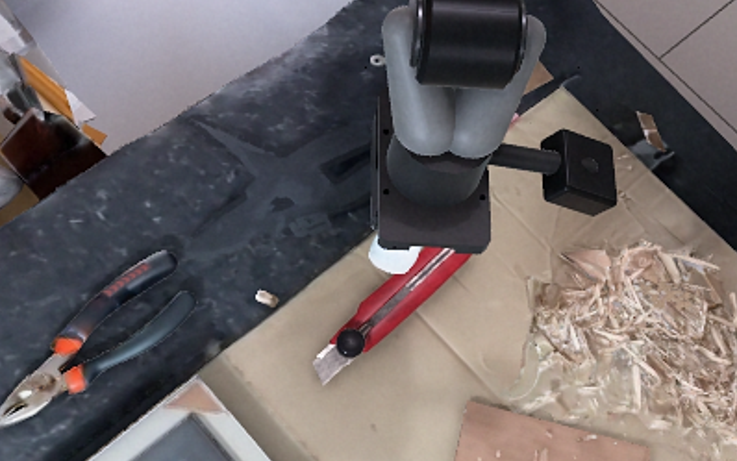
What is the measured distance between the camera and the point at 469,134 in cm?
66.1

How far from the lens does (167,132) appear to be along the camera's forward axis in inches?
37.86

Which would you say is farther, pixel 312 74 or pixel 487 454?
pixel 312 74

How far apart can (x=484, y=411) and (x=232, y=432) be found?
0.604ft

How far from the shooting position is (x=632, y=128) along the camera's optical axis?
101.8 cm

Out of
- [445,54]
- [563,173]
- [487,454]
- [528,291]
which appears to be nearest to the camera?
[445,54]

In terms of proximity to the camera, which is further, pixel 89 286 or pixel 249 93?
pixel 249 93

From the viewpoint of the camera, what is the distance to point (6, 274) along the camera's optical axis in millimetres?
898

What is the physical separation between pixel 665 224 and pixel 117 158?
1.429ft

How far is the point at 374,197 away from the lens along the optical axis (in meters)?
0.737

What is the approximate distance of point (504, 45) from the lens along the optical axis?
0.623 metres

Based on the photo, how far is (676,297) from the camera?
3.130 feet

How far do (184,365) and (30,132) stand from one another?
0.790ft

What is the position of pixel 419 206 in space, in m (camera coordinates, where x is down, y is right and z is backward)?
(-0.014, 0.030, -0.713)

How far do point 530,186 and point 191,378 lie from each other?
1.027ft

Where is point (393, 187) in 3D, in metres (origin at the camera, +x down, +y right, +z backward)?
(-0.025, 0.015, -0.716)

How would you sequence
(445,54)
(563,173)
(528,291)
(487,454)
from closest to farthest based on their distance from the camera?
(445,54) → (563,173) → (487,454) → (528,291)

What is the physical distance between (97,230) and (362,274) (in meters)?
0.204

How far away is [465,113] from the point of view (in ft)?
2.162

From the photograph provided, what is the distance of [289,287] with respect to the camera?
3.027 ft

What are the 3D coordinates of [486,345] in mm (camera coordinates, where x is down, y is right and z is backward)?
(85, 87, -921)

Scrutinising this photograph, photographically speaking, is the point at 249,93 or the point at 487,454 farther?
the point at 249,93

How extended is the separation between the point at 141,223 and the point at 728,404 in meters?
0.458
